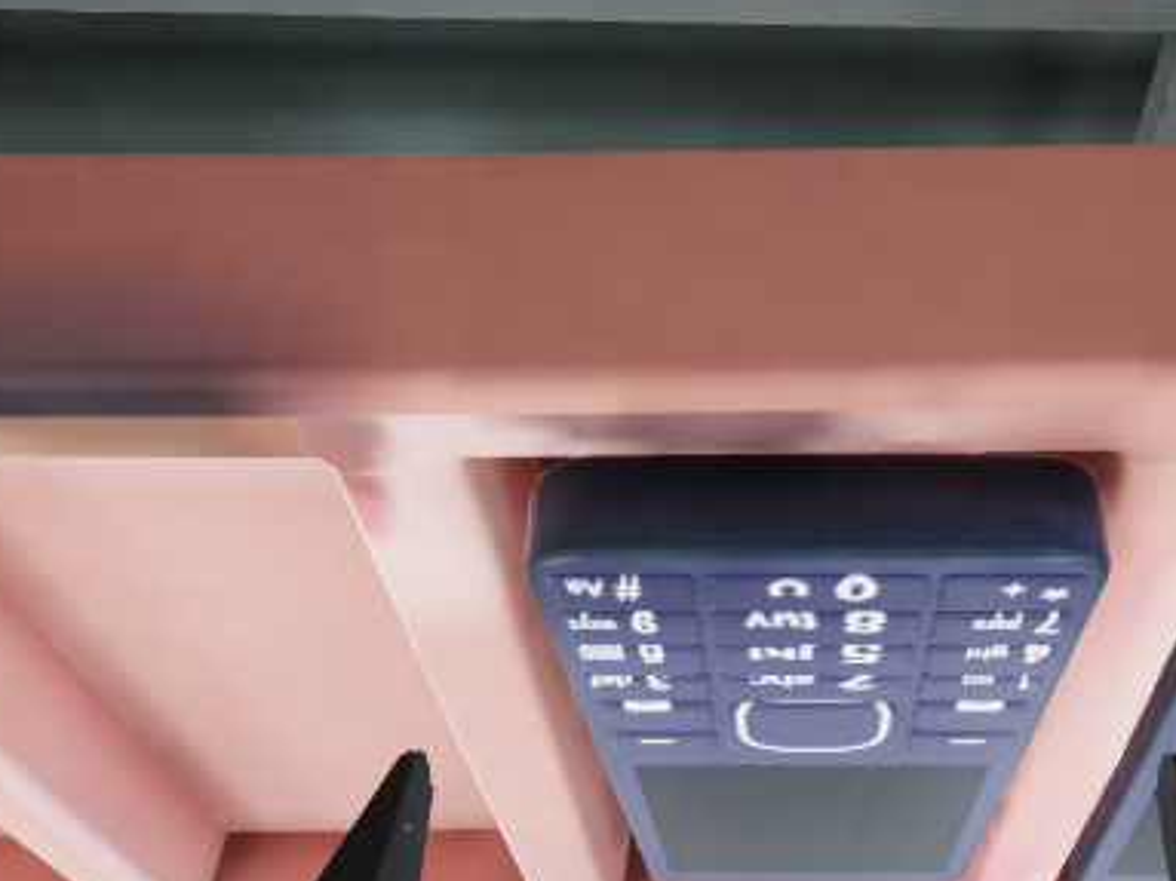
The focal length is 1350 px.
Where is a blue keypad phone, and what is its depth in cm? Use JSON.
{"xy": [895, 612], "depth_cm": 13.1}
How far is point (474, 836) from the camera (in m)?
0.25
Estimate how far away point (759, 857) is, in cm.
21.9
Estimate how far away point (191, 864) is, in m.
0.24
